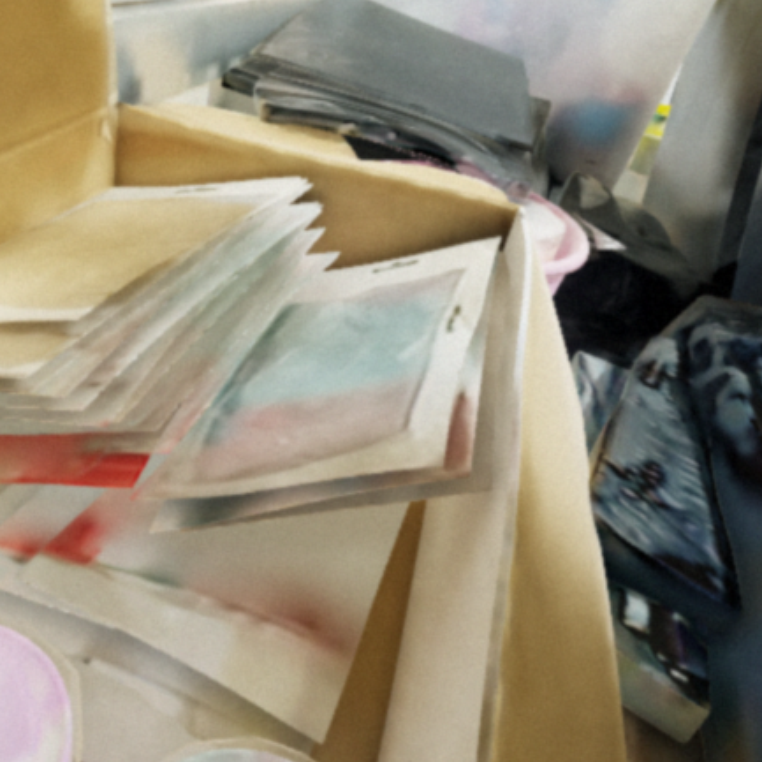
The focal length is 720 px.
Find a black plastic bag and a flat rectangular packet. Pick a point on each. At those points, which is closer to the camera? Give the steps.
Black plastic bag: at (468, 99), depth ≈ 60.9 cm
Flat rectangular packet: at (219, 458), depth ≈ 27.6 cm
Compare the depths: 27.6 < 60.9
Closer to the camera: flat rectangular packet
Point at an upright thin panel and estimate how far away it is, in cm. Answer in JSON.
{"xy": [706, 109], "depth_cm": 71.1}
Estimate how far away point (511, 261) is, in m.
0.378
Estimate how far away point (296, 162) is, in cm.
43.2
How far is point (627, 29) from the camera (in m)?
0.758
